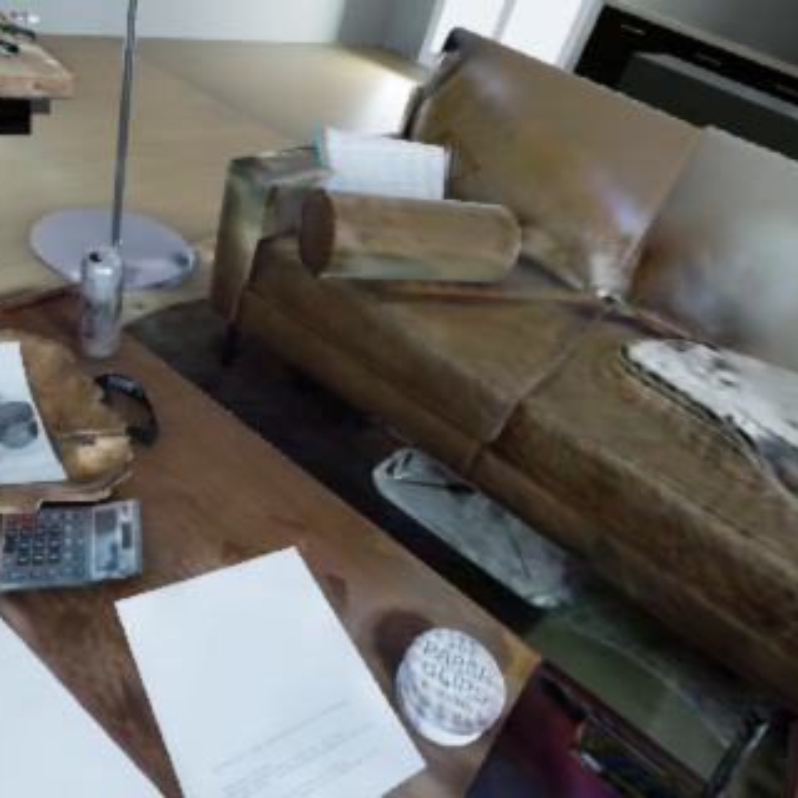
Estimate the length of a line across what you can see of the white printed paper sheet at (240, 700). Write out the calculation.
Physical size: about 21.4 cm
Edges: (161, 730), (361, 657)
Size in the image = sqrt((361 - 161)^2 + (730 - 657)^2) = 213 px
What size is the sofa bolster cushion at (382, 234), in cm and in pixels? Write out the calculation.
Physical size: about 48.5 cm
Edges: (297, 230), (520, 242)
Size in the image = sqrt((520 - 297)^2 + (242 - 230)^2) = 223 px
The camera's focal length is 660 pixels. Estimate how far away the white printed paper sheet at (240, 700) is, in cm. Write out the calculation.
Distance = focal length * physical size / size in the image = 660 * 21.4 / 213 = 66.3 cm
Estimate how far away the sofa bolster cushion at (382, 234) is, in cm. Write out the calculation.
Distance = focal length * physical size / size in the image = 660 * 48.5 / 223 = 143.5 cm
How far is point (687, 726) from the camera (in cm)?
124.7
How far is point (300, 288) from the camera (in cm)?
139.7
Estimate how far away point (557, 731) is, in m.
0.788
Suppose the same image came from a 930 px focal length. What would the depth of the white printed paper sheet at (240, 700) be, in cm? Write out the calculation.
Distance = focal length * physical size / size in the image = 930 * 21.4 / 213 = 93.4 cm
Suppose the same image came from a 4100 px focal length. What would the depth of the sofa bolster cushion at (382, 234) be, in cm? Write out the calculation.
Distance = focal length * physical size / size in the image = 4100 * 48.5 / 223 = 891.7 cm
